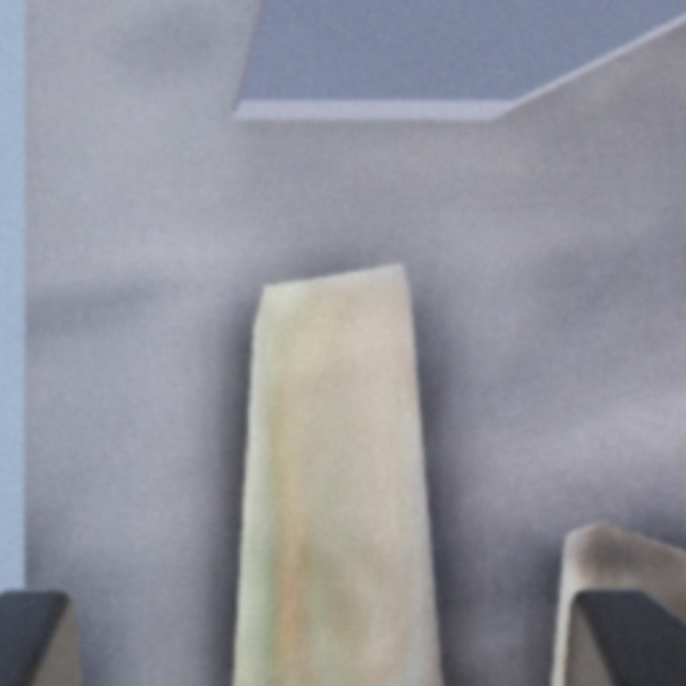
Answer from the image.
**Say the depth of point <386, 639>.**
Maybe 10.5 cm.

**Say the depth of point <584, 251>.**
Maybe 12.4 cm.

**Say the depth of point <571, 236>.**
Maybe 12.4 cm.

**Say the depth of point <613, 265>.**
Maybe 12.4 cm.

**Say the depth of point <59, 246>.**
Maybe 11.4 cm.

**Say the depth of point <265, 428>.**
Maybe 10.8 cm.

